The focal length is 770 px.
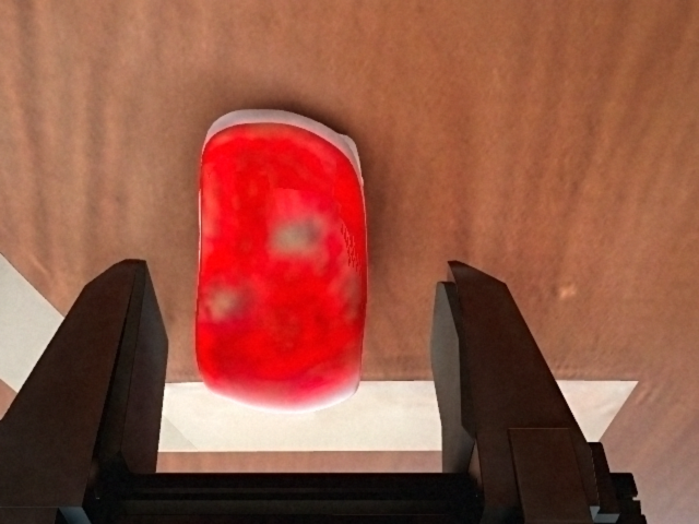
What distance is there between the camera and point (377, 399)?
19.0cm

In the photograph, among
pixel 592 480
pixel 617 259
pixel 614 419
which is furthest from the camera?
pixel 614 419

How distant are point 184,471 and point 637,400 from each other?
0.397 ft

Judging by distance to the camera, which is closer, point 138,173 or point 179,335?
point 138,173

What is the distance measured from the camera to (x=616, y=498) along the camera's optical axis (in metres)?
0.11

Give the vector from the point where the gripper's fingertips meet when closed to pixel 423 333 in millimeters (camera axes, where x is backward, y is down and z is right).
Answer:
(-32, 9, 25)

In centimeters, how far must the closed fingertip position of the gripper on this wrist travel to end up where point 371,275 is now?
2.3

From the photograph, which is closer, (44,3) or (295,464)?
(44,3)

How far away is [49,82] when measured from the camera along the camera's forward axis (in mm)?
127

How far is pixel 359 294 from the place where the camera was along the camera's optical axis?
12.7cm

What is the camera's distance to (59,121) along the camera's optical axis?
0.13 meters

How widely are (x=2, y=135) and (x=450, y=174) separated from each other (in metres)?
0.08

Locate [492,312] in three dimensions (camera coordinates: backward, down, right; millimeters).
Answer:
(-124, 8, 23)

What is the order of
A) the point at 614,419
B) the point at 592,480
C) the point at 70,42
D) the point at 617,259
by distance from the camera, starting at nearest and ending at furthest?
the point at 592,480 → the point at 70,42 → the point at 617,259 → the point at 614,419

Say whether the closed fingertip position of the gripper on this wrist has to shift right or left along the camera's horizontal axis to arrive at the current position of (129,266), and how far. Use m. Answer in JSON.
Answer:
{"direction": "left", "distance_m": 0.029}

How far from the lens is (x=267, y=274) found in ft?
0.39

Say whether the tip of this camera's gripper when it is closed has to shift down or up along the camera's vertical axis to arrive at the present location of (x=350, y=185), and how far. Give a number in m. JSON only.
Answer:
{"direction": "up", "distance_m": 0.020}

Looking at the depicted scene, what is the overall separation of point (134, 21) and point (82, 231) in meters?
0.05

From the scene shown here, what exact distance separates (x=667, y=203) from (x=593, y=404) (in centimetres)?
6.6

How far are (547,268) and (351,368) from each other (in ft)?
0.16

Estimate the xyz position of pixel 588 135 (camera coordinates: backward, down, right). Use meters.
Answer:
(-0.137, -0.022, 0.042)

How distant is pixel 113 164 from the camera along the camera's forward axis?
139 millimetres

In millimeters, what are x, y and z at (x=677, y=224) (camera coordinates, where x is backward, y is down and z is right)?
(-152, -7, 65)

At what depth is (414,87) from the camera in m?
0.13

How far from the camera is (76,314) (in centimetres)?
12.4

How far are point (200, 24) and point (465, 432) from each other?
74 mm
